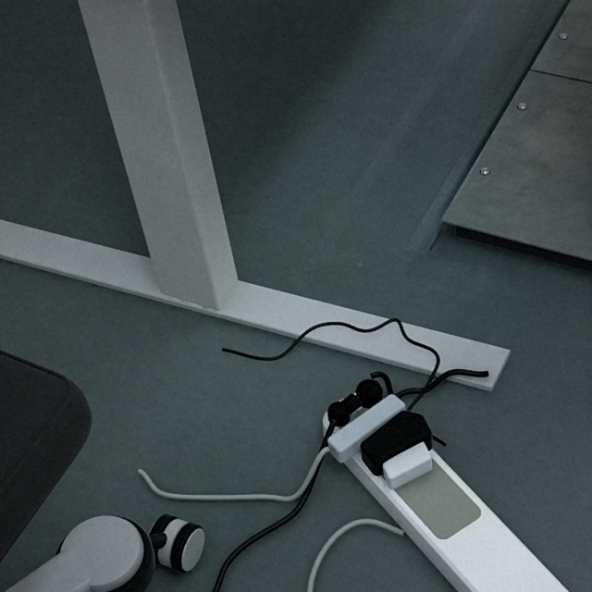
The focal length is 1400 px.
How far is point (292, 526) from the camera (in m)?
1.490
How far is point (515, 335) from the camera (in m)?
1.630
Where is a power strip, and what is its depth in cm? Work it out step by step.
Pixel: (442, 532)
Opposite edges: (408, 535), (465, 483)
Apparent size = √((465 − 408)² + (535 − 483)²) = 77 px
Actual size ≈ 7.9 cm
Distance = focal length × actual size / apparent size = 1400 × 7.9 / 77 = 143.6 cm
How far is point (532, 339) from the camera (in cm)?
162.2
